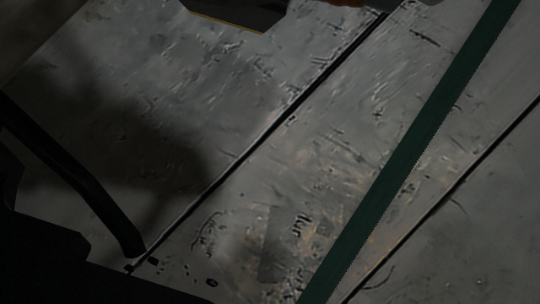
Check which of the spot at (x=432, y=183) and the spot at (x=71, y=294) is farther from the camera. the spot at (x=432, y=183)
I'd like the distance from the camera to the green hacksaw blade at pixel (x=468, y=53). around 98.4 cm
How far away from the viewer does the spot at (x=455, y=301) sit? around 94.0 cm
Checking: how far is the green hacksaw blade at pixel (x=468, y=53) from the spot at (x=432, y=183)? around 7.1 cm
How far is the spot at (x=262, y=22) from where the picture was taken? around 84.1 cm
